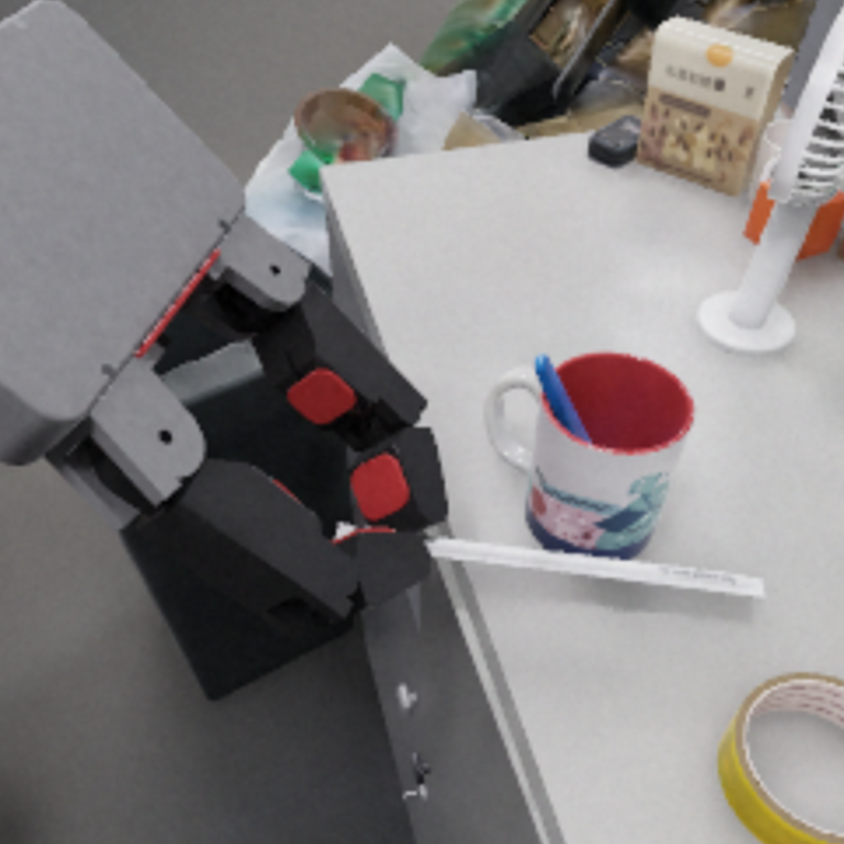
**Question:** Quick one: is the cream box at x=698, y=103 under 0.05 meters wide?
**Answer:** no

**Question:** The cream box at x=698, y=103 and the white paper wrapped straw at x=684, y=572: which one is nearer to the camera?
**Answer:** the white paper wrapped straw

